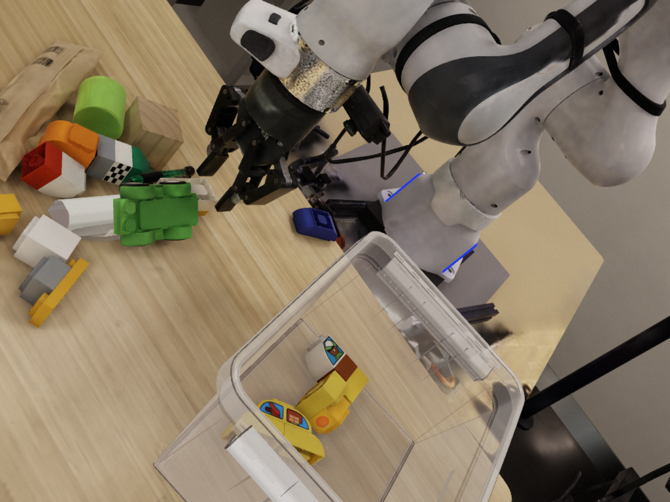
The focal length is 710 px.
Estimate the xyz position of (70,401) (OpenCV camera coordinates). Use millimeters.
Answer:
(-216, 123, 578)

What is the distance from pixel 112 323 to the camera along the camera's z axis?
64.8cm

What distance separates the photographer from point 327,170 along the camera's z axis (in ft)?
3.999

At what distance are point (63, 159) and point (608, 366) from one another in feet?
2.703

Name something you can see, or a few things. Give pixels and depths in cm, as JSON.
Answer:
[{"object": "green toy car", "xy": [175, 199], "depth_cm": 72.3}, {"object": "brown paper bag", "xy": [57, 77], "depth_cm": 75.3}, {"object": "yellow toy block", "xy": [331, 410], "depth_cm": 71.3}]

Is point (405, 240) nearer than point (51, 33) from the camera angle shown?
No

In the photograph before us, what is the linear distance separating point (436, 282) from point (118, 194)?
554mm

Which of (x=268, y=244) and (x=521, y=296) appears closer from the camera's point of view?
(x=268, y=244)

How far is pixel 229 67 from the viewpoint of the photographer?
2.604 metres

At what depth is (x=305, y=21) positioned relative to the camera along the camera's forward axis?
2.091 ft

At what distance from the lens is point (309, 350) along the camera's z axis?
30.82 inches

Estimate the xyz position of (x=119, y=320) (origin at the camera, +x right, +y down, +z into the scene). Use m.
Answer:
(-0.200, 0.065, 0.655)

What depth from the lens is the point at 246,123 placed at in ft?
2.395

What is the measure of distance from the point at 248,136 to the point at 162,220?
12.5 centimetres

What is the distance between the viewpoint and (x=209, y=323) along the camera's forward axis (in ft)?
2.377

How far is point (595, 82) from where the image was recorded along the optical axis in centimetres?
92.8

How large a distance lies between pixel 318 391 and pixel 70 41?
1.680 feet
